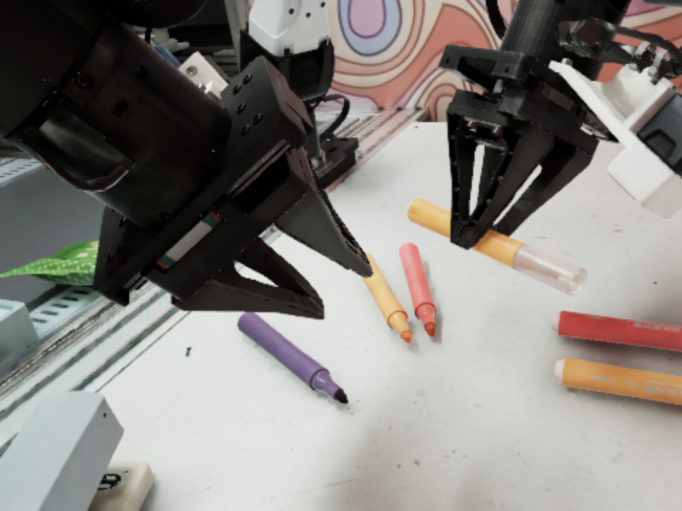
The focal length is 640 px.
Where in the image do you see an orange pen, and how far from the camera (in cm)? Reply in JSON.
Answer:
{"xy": [397, 320], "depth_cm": 42.6}

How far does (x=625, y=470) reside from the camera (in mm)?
304

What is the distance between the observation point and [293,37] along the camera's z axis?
584mm

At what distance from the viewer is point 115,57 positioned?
213mm

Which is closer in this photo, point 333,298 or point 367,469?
point 367,469

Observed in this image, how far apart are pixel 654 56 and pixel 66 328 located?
447 millimetres

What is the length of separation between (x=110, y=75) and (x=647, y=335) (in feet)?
1.061

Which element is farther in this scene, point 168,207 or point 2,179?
point 2,179

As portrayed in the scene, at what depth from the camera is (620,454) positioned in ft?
1.026

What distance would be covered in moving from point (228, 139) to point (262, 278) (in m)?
0.298

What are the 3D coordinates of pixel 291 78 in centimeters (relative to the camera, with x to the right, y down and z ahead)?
(-4.6, -16.8, 61.0)

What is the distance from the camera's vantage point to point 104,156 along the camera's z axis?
21.3 centimetres

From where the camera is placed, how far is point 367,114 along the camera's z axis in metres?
0.958

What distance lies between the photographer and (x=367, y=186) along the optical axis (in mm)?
685

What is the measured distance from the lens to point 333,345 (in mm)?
432

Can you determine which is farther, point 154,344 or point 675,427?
point 154,344

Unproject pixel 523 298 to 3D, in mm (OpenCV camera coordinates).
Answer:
(131, 31, 450)

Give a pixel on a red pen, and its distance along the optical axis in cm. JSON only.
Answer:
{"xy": [677, 342], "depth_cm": 36.7}

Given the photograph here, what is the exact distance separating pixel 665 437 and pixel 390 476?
0.468 ft
